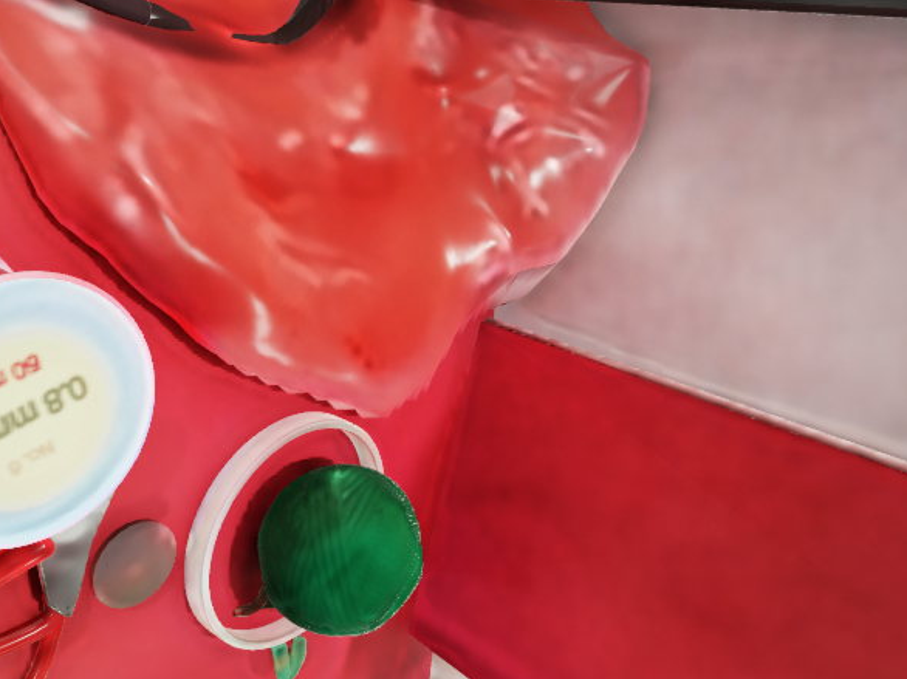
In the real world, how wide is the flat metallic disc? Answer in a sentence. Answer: I'd say 3 cm.
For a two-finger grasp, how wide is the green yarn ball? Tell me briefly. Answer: Maybe 5 cm.
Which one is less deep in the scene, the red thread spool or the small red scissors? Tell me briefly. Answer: The red thread spool.
